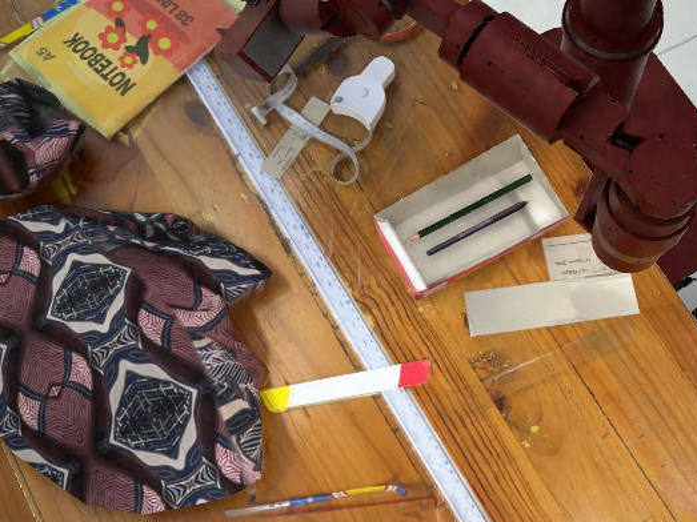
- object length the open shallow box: 197 mm
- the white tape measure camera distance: 1173 mm
